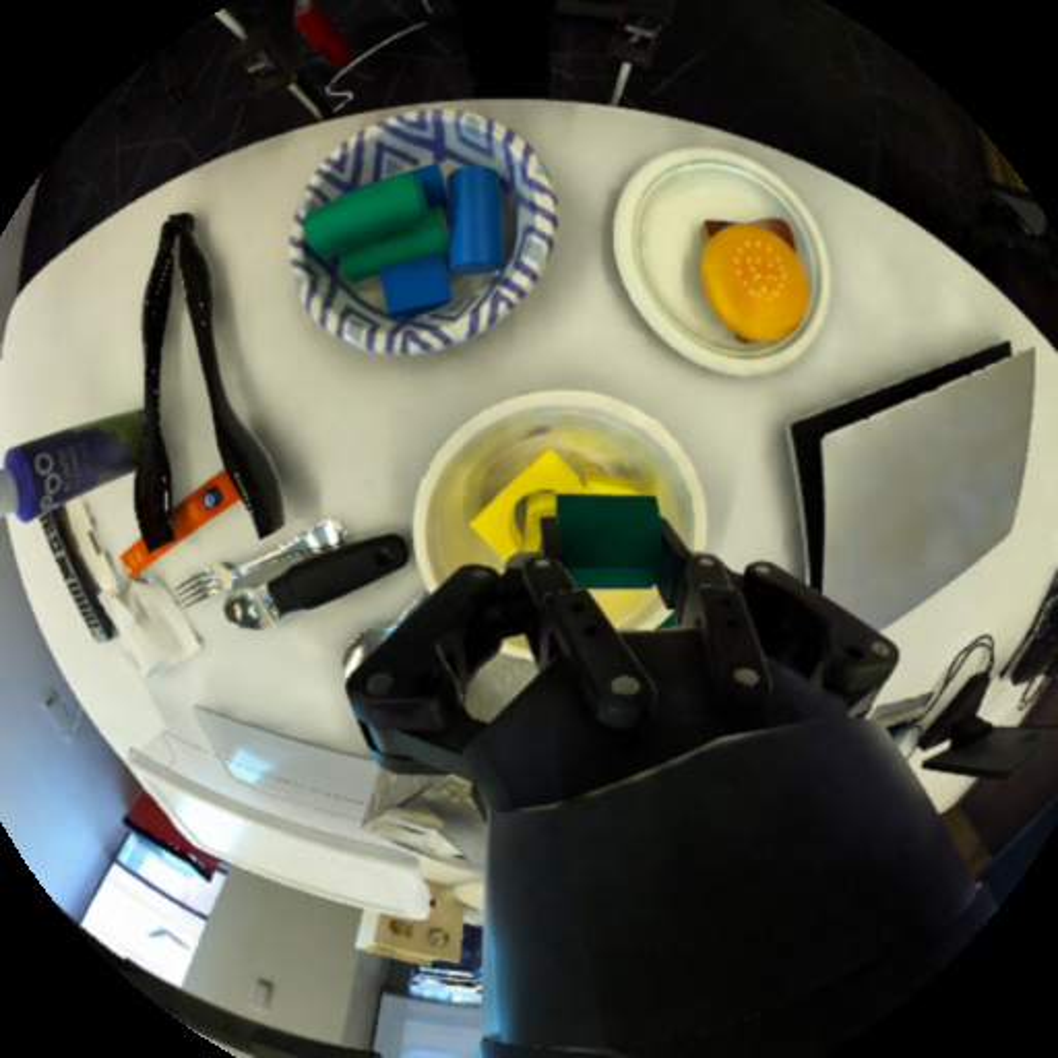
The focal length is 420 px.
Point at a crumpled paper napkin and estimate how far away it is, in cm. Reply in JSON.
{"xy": [149, 620], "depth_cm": 28.7}
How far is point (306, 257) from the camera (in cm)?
17.5
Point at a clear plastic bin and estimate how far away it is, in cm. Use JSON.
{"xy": [331, 775], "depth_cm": 32.7}
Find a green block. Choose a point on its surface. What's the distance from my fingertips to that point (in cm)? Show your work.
Where the fingertips would meet: at (601, 537), depth ≈ 17.1 cm
Green block: at (627, 552), depth ≈ 15.1 cm
Ahead = object depth − fingertip depth = 15.1 − 17.1 = -2.0 cm
Right of the fingertips ≈ 0.6 cm
Down from the fingertips ≈ 0.5 cm
Straight-line distance = √(ahead² + right² + down²) = √((-2.0)² + 0.6² + 0.5²) = 2.1 cm
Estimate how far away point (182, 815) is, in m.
0.271
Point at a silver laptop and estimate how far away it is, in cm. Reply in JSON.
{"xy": [870, 505], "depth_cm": 22.0}
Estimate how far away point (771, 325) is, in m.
0.191
